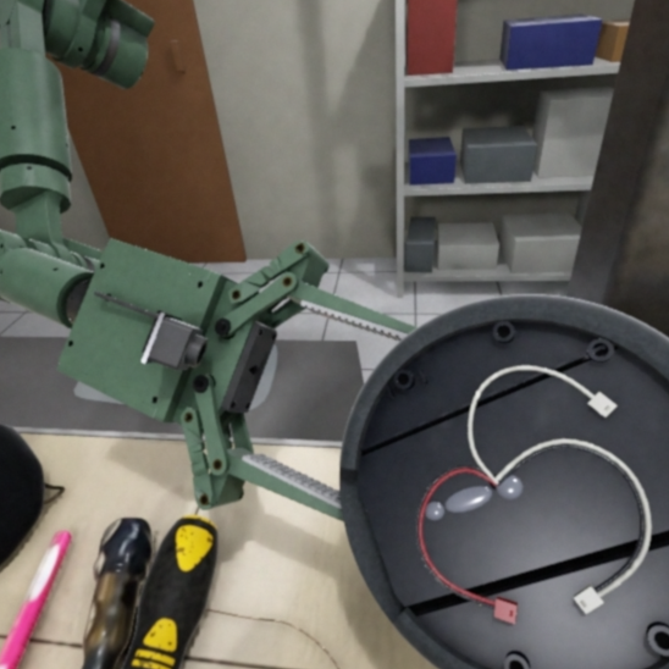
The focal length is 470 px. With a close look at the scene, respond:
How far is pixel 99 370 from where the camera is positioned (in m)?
0.293

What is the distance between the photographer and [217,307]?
282mm

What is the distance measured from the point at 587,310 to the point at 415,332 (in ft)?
0.219

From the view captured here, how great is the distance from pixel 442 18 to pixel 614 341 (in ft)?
6.350

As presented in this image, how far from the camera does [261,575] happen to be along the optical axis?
317mm

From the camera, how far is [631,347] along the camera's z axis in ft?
0.546

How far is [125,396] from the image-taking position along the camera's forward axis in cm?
28.3

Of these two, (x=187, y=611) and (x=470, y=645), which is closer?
(x=470, y=645)

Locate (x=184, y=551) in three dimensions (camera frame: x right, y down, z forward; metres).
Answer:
(-0.093, 0.134, 0.294)

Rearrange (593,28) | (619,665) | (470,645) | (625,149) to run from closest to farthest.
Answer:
(619,665) → (470,645) → (625,149) → (593,28)

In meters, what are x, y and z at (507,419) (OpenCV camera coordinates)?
(0.067, 0.033, 0.184)

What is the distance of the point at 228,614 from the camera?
297 millimetres

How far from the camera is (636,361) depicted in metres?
0.169

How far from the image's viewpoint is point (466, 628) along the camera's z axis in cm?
17.7

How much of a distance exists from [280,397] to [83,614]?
148.8 centimetres

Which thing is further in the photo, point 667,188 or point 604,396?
point 667,188

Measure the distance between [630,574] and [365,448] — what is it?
0.102m
